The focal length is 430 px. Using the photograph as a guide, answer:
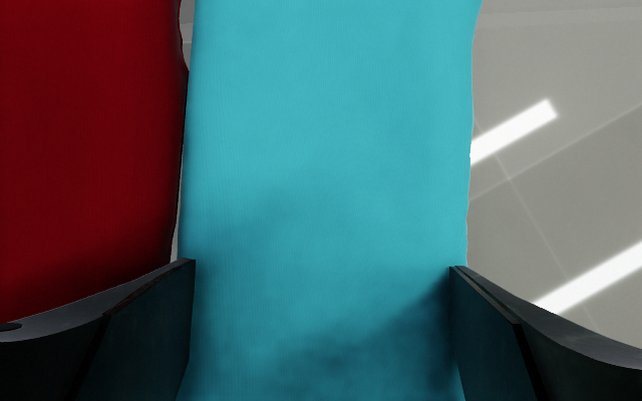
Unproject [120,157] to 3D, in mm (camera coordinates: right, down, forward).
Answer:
(-62, -13, 133)

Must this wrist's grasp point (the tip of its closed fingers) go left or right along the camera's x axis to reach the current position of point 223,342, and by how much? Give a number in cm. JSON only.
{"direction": "left", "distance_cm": 3.0}

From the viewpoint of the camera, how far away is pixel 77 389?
0.08 meters

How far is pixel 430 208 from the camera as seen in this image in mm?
140

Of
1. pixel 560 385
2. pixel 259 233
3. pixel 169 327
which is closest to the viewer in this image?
pixel 560 385

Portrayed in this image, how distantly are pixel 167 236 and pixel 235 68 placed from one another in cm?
6.2

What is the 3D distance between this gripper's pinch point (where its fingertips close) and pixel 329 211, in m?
0.01

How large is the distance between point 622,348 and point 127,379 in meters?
0.10

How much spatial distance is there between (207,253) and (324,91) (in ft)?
0.21

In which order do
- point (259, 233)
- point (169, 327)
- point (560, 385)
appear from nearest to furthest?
point (560, 385), point (169, 327), point (259, 233)

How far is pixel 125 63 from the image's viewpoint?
134 mm

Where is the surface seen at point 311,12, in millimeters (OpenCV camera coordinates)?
(-3, -61, 139)

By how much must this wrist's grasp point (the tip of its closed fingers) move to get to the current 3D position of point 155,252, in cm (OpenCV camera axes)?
(-5.5, -0.1, 0.0)

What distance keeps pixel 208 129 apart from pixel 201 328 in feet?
0.21

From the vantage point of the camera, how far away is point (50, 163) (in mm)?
129

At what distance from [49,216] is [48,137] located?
0.077ft

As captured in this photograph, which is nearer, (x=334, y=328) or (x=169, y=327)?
(x=169, y=327)

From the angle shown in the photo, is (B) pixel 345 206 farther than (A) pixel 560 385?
Yes

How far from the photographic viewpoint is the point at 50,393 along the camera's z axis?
2.87 inches

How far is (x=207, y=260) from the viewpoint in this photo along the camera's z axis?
137mm

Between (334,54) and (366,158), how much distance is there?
36 mm

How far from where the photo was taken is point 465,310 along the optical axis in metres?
0.12

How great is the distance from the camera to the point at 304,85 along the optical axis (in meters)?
0.14

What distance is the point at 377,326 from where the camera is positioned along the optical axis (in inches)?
5.53

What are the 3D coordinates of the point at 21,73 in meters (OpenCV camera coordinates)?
(-0.089, -0.038, 0.128)

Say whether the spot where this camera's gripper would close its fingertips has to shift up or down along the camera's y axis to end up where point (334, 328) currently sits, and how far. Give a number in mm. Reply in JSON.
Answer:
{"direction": "down", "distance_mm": 23}

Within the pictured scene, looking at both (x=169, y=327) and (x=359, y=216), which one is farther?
(x=359, y=216)
